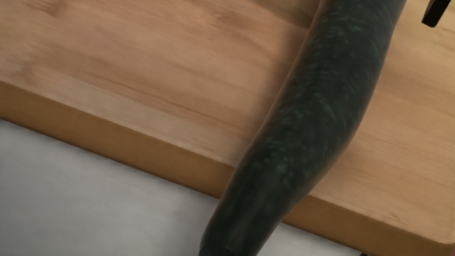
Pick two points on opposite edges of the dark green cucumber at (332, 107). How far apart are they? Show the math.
Real size ≈ 3.7 cm
Edges: (283, 84), (361, 121)
Size in the image = sqrt((361 - 283)^2 + (121 - 84)^2) = 86 px
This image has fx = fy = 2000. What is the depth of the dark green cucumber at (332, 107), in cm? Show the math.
Distance = focal length * real size / size in the image = 2000 * 3.7 / 86 = 86.0 cm
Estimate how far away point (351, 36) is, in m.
0.89
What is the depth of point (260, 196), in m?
0.76
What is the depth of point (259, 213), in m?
0.75
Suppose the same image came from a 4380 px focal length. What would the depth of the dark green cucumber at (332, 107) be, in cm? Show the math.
Distance = focal length * real size / size in the image = 4380 * 3.7 / 86 = 188.4 cm
